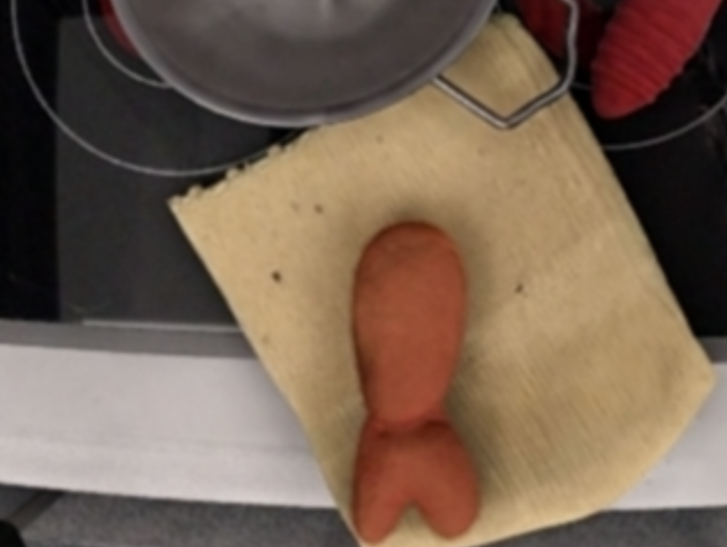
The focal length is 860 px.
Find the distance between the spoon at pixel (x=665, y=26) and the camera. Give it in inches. 7.7 in.
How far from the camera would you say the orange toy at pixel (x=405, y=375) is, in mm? 195 mm.
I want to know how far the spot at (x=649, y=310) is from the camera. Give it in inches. 8.4 in.
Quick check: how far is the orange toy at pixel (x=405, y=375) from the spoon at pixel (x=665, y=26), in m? 0.106 m.
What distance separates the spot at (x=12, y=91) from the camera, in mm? 231 mm.
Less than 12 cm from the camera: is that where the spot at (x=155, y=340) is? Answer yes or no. No.
